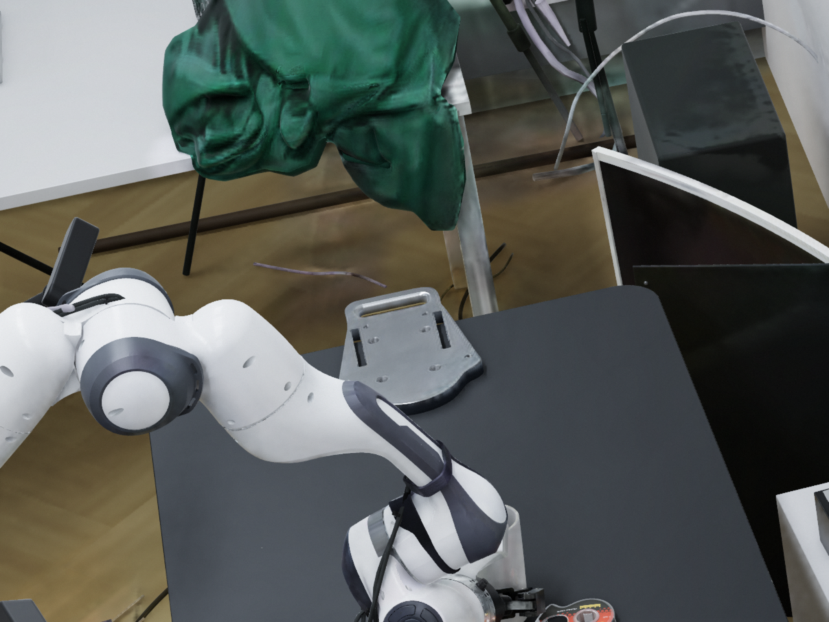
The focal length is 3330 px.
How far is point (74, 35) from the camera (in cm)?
548.3
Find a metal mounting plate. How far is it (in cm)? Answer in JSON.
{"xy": [394, 367], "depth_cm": 434.0}
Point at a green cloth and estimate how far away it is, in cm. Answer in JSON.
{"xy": [233, 99], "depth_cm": 502.9}
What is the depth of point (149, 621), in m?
5.288
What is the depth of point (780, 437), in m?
4.839
